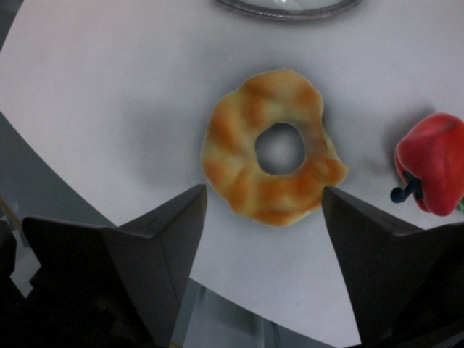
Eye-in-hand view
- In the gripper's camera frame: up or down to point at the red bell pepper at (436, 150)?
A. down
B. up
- B
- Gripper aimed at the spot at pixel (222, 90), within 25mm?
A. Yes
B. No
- B
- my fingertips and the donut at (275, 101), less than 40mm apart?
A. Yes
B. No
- B
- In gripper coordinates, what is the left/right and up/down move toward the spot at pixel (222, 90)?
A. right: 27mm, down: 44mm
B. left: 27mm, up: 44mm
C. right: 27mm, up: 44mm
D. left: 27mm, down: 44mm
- B
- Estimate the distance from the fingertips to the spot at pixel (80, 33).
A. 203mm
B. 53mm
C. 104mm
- A
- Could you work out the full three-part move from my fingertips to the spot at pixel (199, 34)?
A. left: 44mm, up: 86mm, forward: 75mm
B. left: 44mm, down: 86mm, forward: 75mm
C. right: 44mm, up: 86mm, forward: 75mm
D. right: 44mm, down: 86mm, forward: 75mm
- A
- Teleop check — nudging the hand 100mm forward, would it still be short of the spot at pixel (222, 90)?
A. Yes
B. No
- B
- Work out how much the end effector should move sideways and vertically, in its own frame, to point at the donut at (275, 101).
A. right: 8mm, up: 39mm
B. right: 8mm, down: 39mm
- A
